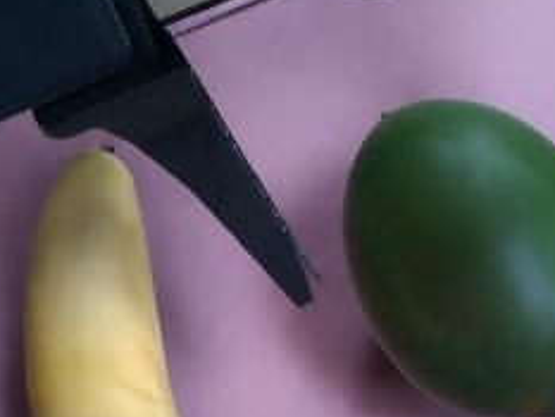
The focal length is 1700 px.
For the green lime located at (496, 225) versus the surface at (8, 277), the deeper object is the surface at (8, 277).
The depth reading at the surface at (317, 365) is forty-one centimetres.
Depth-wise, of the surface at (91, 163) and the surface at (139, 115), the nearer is the surface at (139, 115).
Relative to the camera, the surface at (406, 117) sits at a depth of thirty-eight centimetres.
